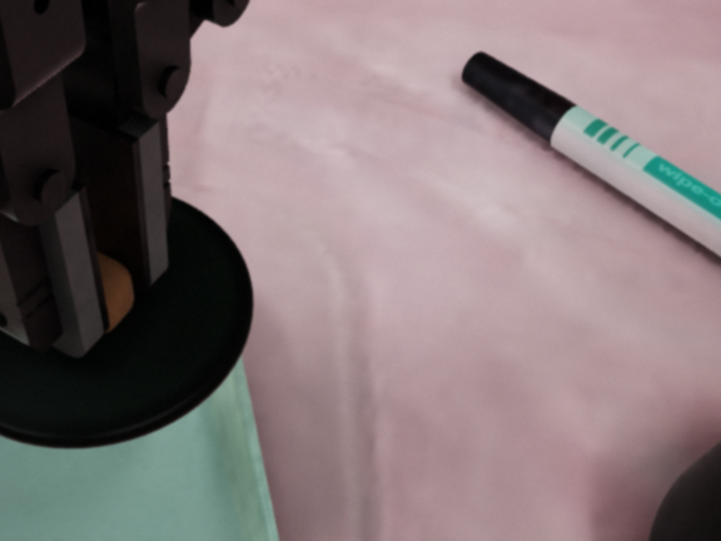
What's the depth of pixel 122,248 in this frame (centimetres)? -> 16.7
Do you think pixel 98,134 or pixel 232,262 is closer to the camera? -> pixel 98,134
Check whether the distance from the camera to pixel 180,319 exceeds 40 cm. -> no
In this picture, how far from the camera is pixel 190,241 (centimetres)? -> 19.0
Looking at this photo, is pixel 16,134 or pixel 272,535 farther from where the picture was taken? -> pixel 272,535
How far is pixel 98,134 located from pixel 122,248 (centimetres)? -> 2.4
